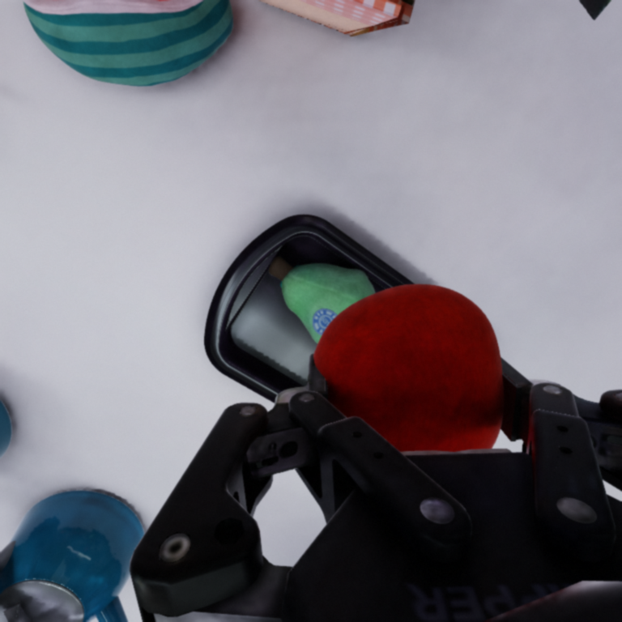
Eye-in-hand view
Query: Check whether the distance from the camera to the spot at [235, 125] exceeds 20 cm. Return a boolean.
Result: True
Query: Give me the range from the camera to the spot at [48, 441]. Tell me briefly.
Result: Somewhere near 35.3 cm.
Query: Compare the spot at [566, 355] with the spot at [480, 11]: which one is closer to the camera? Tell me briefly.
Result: It's the spot at [480, 11].
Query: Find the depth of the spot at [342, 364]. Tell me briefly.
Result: The camera is 13.1 cm from the spot at [342, 364].
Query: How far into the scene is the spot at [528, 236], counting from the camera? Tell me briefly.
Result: Its depth is about 32.4 cm.
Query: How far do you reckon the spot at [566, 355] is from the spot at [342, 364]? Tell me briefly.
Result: It comes to 33.2 cm.
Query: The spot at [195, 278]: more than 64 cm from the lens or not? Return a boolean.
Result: False
